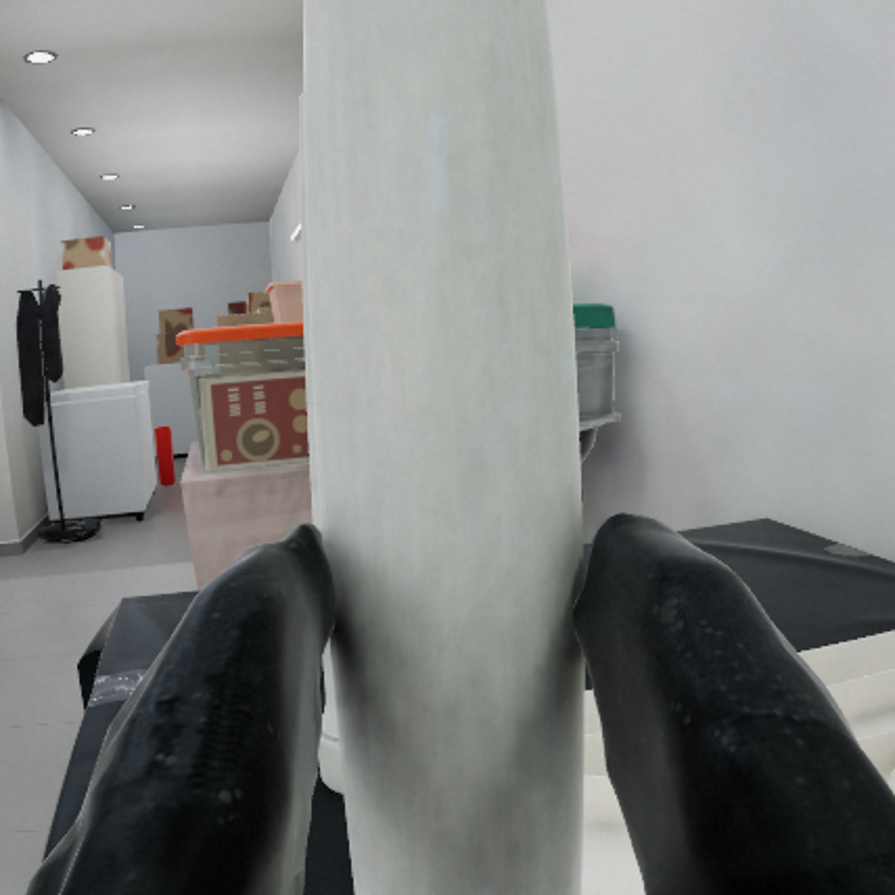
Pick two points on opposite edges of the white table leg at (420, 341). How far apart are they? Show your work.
True size ~ 3.1 cm
Edges: (311, 347), (575, 334)
Size in pixels = sqrt((575 - 311)**2 + (347 - 334)**2) = 264 px
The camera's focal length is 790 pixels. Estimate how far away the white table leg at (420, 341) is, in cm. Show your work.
Distance from the camera = focal length * true size / size in pixels = 790 * 3.1 / 264 = 9.3 cm
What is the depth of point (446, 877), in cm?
9.5
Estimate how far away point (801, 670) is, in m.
0.063
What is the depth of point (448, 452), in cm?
8.5
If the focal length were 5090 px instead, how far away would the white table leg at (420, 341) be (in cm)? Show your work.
Distance from the camera = focal length * true size / size in pixels = 5090 * 3.1 / 264 = 59.8 cm
